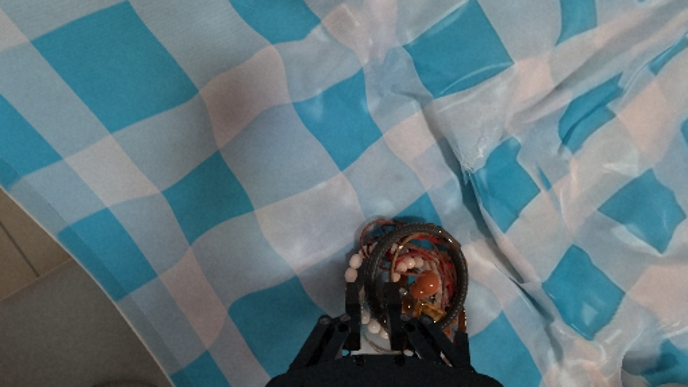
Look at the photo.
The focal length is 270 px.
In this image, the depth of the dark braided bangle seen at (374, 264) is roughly 0.165 m.
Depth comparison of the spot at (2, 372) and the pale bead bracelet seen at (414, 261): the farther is the spot at (2, 372).
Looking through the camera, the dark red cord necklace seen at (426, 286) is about 0.170 m away.
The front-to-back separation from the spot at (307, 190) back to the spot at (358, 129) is 0.028 m.
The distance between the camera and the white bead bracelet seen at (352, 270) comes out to 0.181 m.
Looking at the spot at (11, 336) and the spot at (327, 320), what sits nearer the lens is the spot at (327, 320).
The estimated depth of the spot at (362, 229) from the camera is 0.189 m.
